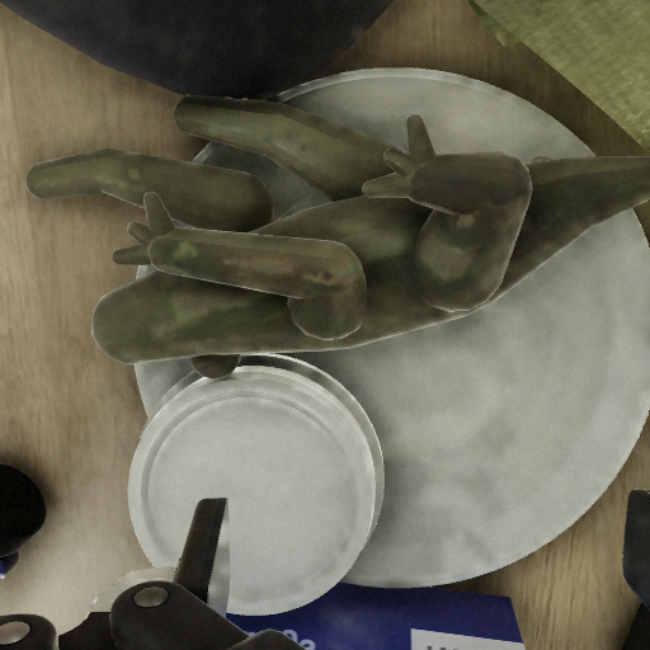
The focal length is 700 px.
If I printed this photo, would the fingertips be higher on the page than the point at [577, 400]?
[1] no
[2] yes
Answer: [1] no
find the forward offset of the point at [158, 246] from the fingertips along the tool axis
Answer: 0.023 m
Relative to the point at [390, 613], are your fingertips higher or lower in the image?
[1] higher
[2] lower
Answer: [1] higher
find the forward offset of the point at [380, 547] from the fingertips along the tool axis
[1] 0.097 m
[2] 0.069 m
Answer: [2] 0.069 m
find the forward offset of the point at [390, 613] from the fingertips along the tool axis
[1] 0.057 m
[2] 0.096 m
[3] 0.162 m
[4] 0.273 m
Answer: [1] 0.057 m
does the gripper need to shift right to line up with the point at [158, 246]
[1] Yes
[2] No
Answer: [2] No
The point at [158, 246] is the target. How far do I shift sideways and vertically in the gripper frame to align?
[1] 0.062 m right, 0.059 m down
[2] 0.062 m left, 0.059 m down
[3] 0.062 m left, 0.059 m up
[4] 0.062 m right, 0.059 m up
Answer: [3] 0.062 m left, 0.059 m up
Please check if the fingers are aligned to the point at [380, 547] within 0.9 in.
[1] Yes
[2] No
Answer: [2] No
